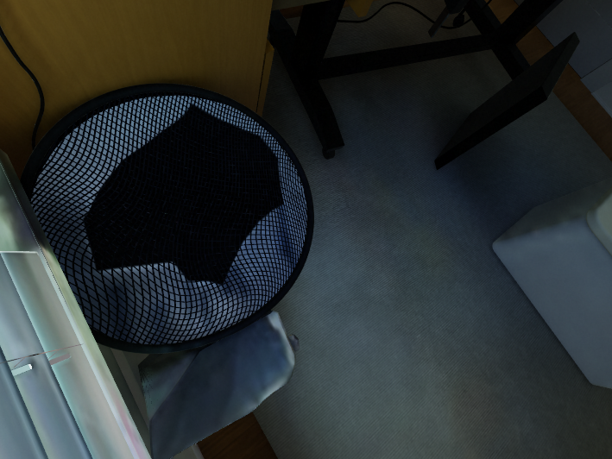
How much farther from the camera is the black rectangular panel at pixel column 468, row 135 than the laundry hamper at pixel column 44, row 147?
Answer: 685 millimeters
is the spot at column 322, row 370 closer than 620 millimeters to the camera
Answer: no
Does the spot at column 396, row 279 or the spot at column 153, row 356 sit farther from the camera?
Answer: the spot at column 396, row 279
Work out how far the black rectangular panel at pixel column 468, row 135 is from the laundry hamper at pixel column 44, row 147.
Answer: 1186 millimeters
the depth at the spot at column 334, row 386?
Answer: 805 millimeters
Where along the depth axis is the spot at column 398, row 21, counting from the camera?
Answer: 1382 millimeters
